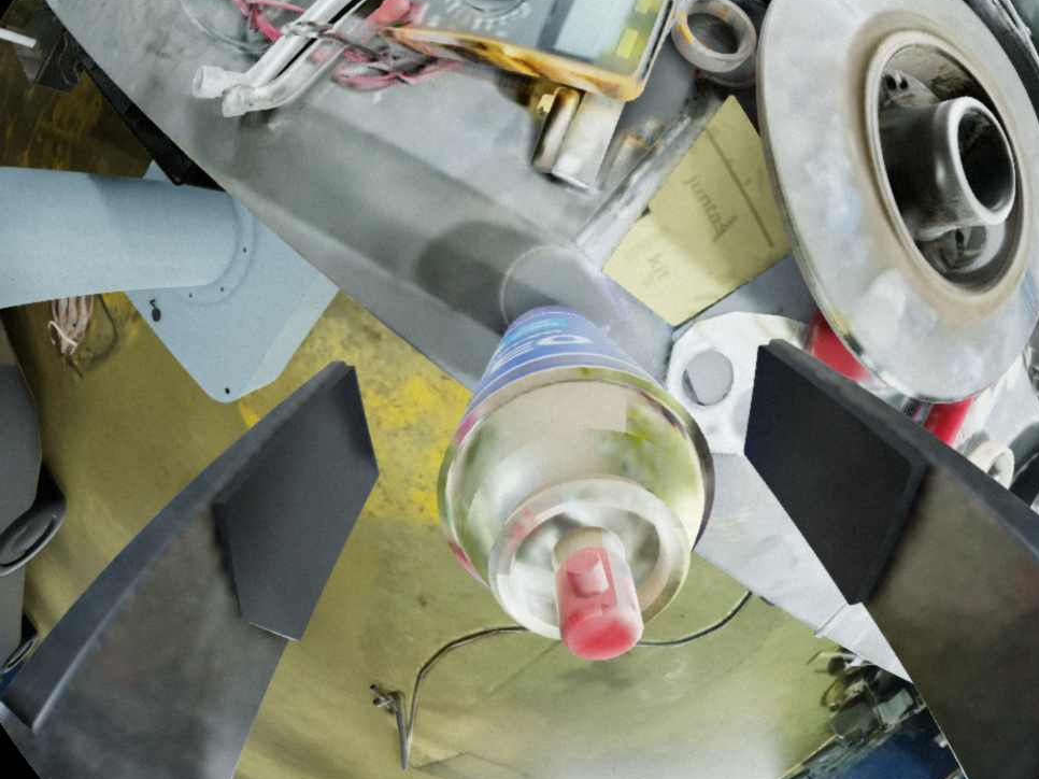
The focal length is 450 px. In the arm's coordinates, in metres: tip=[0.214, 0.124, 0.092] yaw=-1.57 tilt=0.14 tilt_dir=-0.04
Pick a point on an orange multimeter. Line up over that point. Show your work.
Orange multimeter: pixel (555, 15)
Going straight down, the gripper lands at: (548, 330)
Gap right in the picture ≈ 0.009 m
Gap up in the picture ≈ 0.154 m
Picture right, in the arm's axes = (cos(yaw), sin(yaw)) = (cos(-1.57), sin(-1.57)) = (0.001, -1.000)
Picture up, in the arm's axes = (-sin(yaw), cos(yaw)) = (1.000, 0.001)
Move = gap right * picture right + gap up * picture up = 0.009 * (0.001, -1.000) + 0.154 * (1.000, 0.001) = (0.154, -0.009) m
New position = tip + move = (0.214, 0.124) + (0.154, -0.009) = (0.368, 0.115) m
Distance to move = sqrt(0.154^2 + (-0.009)^2) = 0.154 m
Lined up to begin with (within 0.02 m)? 0.154 >= 0.02, so no
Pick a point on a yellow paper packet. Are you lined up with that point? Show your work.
Yellow paper packet: pixel (684, 244)
Going straight down, the gripper lands at: (548, 330)
Gap right in the picture ≈ 0.073 m
Gap up in the picture ≈ 0.043 m
Picture right, in the arm's axes = (cos(yaw), sin(yaw)) = (cos(-1.57), sin(-1.57)) = (0.001, -1.000)
Picture up, in the arm's axes = (-sin(yaw), cos(yaw)) = (1.000, 0.001)
Move = gap right * picture right + gap up * picture up = 0.073 * (0.001, -1.000) + 0.043 * (1.000, 0.001) = (0.043, -0.073) m
New position = tip + move = (0.214, 0.124) + (0.043, -0.073) = (0.257, 0.051) m
Distance to move = sqrt(0.043^2 + (-0.073)^2) = 0.085 m
Lined up (within 0.02 m)? 0.085 >= 0.02, so no
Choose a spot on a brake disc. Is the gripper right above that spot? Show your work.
Brake disc: pixel (951, 146)
Going straight down, the gripper lands at: (548, 330)
Gap right in the picture ≈ 0.190 m
Gap up in the picture ≈ 0.095 m
Picture right, in the arm's axes = (cos(yaw), sin(yaw)) = (cos(-1.57), sin(-1.57)) = (0.001, -1.000)
Picture up, in the arm's axes = (-sin(yaw), cos(yaw)) = (1.000, 0.001)
Move = gap right * picture right + gap up * picture up = 0.190 * (0.001, -1.000) + 0.095 * (1.000, 0.001) = (0.095, -0.190) m
New position = tip + move = (0.214, 0.124) + (0.095, -0.190) = (0.309, -0.066) m
Distance to move = sqrt(0.095^2 + (-0.190)^2) = 0.212 m
Lined up (within 0.02 m)? 0.212 >= 0.02, so no
